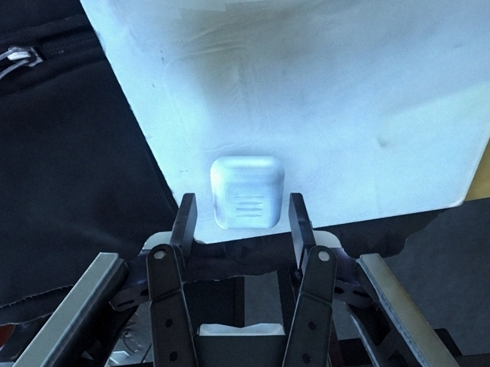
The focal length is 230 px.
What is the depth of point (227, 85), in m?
0.120
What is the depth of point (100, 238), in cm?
17.4
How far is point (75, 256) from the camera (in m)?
0.178
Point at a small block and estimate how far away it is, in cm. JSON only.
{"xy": [247, 206], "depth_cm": 13.6}
